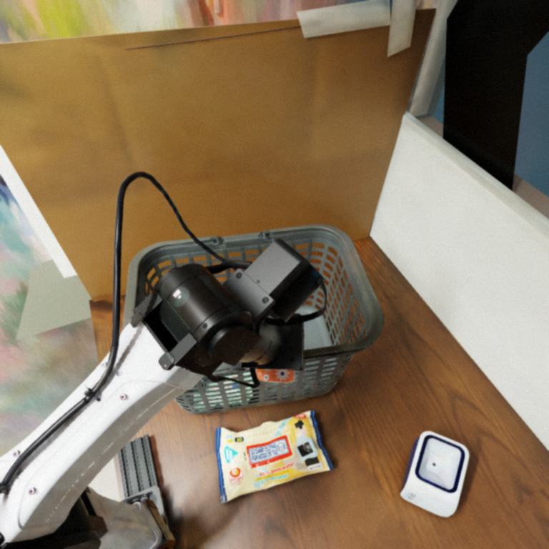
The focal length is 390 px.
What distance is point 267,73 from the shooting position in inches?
28.87

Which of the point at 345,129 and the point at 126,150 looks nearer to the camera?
the point at 126,150

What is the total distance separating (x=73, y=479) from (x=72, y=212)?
650 millimetres

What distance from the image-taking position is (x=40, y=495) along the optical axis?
11.15 inches

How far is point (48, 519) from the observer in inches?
11.76

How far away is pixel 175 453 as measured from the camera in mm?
778

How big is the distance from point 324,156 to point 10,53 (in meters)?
0.617

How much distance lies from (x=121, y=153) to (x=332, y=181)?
50.1cm

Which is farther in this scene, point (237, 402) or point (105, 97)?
point (237, 402)

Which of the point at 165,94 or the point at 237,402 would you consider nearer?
the point at 165,94

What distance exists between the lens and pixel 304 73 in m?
0.754

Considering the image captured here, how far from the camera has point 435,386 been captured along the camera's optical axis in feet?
2.869

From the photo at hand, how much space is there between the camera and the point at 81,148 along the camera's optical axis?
72.3cm

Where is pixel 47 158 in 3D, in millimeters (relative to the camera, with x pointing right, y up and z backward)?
(-421, 215, -717)

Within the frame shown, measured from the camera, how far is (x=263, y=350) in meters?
0.395

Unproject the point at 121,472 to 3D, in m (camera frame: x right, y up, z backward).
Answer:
(-0.292, -0.378, -0.737)

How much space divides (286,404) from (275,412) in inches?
1.15
